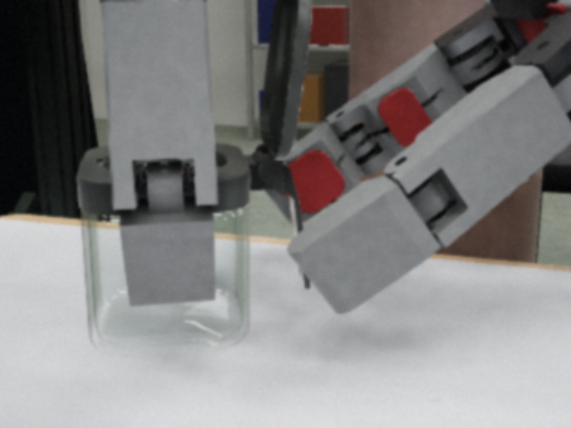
farther from camera: the surface at (489, 396) or the surface at (449, 300)?
the surface at (449, 300)
distance camera the surface at (489, 347)
Report lengths in centimetres.
~35.3 cm
Depth to the surface at (281, 373), please. Report lengths in centimetres.
~33.2 cm
ok so the surface at (528, 0) and the surface at (36, 143), which one is further away from the camera in this shot
the surface at (36, 143)
Quick check: how far is the surface at (449, 300) from the surface at (36, 143), in centimetres?
~132.9 cm
Camera-to-surface at (369, 2) range, in centimetres?
~56.0 cm
